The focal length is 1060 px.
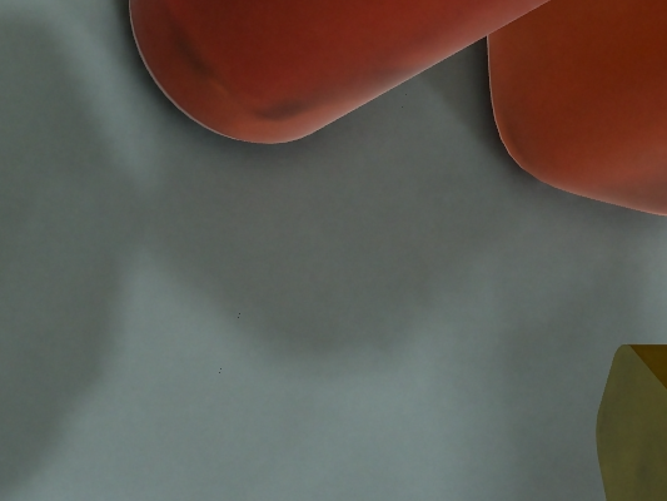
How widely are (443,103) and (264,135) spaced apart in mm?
59

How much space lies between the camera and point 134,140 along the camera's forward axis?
205mm

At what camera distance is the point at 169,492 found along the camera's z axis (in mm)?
195

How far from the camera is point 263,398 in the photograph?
21.0 cm

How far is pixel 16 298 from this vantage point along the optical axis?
0.611 feet

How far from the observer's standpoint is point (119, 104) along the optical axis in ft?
0.67

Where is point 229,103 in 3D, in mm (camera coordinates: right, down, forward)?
(-20, -28, 199)

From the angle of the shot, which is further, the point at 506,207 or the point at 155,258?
the point at 506,207

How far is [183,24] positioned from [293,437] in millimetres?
83

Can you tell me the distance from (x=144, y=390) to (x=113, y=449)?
0.040 ft

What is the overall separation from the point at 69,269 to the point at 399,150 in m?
0.08

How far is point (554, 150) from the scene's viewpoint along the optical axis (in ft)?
0.80

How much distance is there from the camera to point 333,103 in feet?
0.64

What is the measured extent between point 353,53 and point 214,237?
0.180ft

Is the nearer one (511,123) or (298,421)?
(298,421)

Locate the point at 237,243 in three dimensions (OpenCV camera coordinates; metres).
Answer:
(-0.019, -0.001, 0.213)

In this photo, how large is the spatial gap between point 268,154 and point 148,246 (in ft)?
0.12

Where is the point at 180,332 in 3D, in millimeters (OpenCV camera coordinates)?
(-29, 16, 203)

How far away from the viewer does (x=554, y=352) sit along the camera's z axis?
255 millimetres

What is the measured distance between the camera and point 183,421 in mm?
199

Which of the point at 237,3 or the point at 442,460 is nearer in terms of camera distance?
the point at 237,3

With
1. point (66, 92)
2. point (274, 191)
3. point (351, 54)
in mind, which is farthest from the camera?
point (274, 191)

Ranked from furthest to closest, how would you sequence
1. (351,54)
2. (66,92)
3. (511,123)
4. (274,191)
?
1. (511,123)
2. (274,191)
3. (66,92)
4. (351,54)
